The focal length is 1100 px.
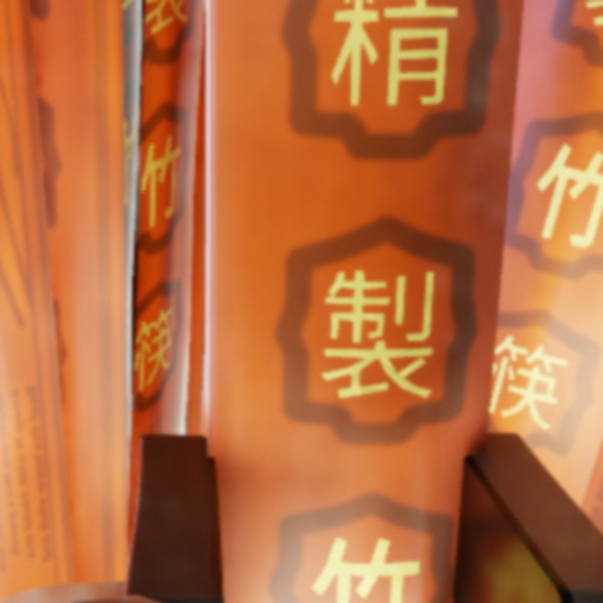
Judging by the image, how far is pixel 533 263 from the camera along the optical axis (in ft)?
0.489

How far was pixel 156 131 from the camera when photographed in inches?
5.77

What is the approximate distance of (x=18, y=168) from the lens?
0.454ft

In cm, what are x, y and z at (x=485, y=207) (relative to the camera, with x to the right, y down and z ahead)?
(1.6, -0.8, 10.1)

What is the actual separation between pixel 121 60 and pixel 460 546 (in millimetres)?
70

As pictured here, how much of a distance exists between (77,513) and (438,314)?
0.262 ft

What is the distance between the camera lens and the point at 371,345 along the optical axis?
10.1cm

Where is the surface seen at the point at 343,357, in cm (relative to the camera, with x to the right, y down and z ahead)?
(0.4, 0.5, 10.1)

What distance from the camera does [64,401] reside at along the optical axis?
15.3 centimetres

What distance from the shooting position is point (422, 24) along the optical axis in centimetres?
9.4

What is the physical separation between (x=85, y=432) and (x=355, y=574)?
0.060 metres

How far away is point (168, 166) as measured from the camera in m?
0.152

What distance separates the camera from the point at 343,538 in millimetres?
106

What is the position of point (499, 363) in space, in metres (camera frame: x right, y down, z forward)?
(0.027, 0.009, 0.156)

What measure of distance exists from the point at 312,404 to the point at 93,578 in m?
0.077

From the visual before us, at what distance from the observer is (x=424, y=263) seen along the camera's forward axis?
0.099 metres
